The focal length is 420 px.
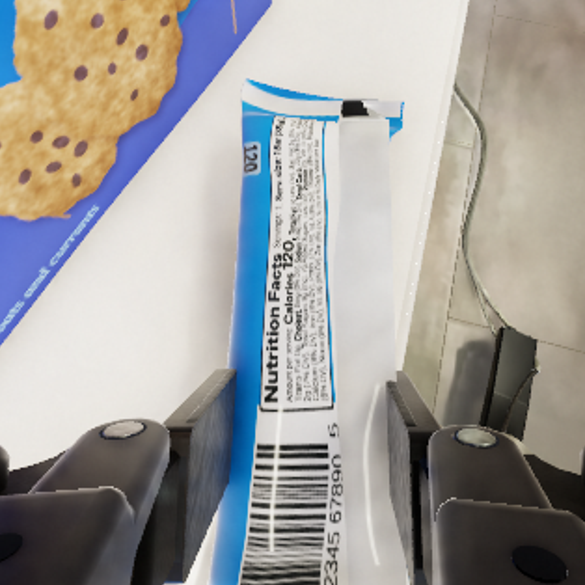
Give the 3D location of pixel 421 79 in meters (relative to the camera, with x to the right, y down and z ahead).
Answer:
(0.052, -0.086, 0.145)

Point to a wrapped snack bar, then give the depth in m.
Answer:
(310, 533), 0.097 m

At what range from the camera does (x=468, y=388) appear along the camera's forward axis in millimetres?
954

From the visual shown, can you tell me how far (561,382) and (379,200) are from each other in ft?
3.411

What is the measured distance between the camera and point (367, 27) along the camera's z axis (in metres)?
0.150

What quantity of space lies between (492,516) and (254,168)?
0.305 ft

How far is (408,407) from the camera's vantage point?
78 mm

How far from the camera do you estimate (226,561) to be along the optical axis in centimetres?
10.1

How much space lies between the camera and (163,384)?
141mm

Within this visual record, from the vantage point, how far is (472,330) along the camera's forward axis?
38.00 inches

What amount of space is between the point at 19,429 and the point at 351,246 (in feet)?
0.376

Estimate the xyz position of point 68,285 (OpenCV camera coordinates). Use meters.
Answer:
(-0.072, -0.007, 0.148)

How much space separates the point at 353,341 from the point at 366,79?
109 millimetres

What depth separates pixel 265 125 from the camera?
10.8 cm

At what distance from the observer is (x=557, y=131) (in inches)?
39.12
